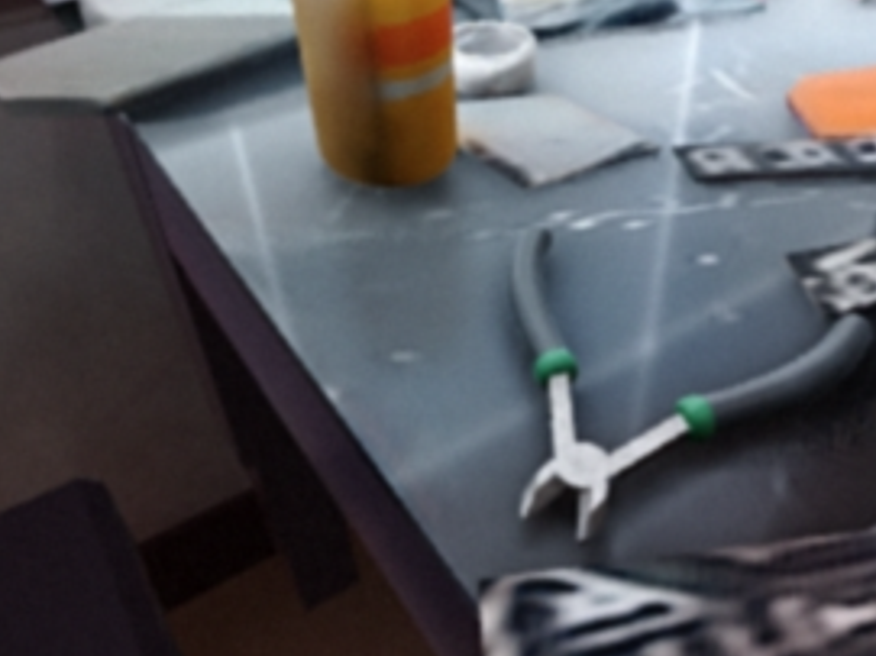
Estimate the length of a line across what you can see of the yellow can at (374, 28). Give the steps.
Actual size ≈ 5.1 cm
Edge pixels: (297, 32), (452, 25)
Apparent size = √((452 - 297)² + (32 - 25)²) = 155 px
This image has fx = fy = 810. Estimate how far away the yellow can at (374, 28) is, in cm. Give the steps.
Distance from the camera = focal length × actual size / apparent size = 810 × 5.1 / 155 = 26.7 cm
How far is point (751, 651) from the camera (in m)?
0.163
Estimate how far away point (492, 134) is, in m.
0.323
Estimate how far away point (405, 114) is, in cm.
27.5
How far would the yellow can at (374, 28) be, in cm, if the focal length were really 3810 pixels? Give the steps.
Distance from the camera = focal length × actual size / apparent size = 3810 × 5.1 / 155 = 125.4 cm
